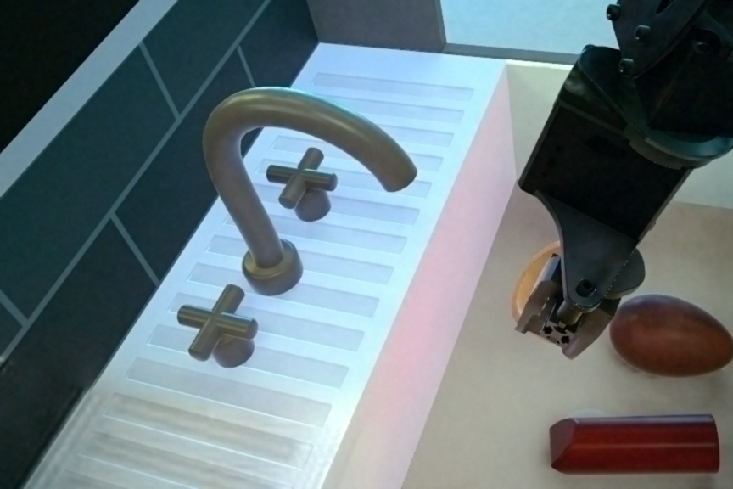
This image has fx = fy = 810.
<question>Quick check: the dark brown egg seen at <672, 347> wider than 90 mm? Write 1 for yes and 0 for no.</question>
<answer>0</answer>
<question>Compute the real length of the dark brown egg seen at <672, 347>. (Unit: millimeters) Tell me briefly.</question>
<answer>Roughly 58 mm.</answer>
